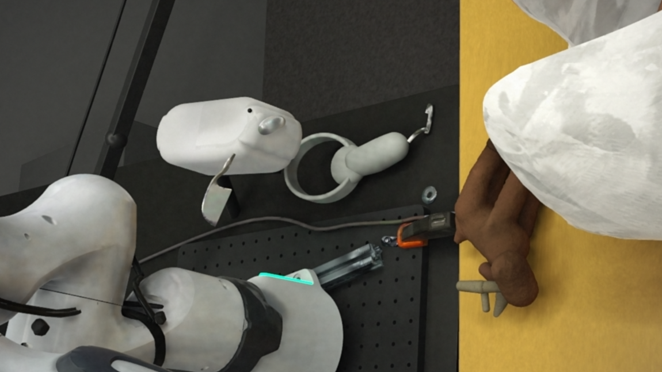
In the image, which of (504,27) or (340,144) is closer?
(504,27)

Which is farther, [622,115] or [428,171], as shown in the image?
[428,171]

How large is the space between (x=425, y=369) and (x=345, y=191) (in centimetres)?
25.9

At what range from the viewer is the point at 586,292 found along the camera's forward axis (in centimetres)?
124.1

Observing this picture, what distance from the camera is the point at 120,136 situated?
159.3cm

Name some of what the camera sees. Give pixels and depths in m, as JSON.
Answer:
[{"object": "controller", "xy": [353, 167], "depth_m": 1.556}, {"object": "headset", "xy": [190, 140], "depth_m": 1.498}, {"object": "brown toy animal", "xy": [507, 271], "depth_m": 1.238}]

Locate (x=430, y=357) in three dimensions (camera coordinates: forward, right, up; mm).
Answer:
(1437, 114, -196)

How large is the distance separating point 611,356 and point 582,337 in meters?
0.040

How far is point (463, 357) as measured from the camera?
1337 millimetres

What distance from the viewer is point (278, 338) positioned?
1.429 metres

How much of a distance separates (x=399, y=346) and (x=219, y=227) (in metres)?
0.406

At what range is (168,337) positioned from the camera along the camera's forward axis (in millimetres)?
1333

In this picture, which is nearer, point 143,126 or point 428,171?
point 428,171

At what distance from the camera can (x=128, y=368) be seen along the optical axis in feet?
2.939

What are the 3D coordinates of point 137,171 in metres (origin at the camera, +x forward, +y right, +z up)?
(1.931, -0.297, 0.023)

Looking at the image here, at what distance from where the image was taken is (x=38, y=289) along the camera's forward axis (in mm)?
1263

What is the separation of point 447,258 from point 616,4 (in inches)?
14.32

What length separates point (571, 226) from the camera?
1.275 meters
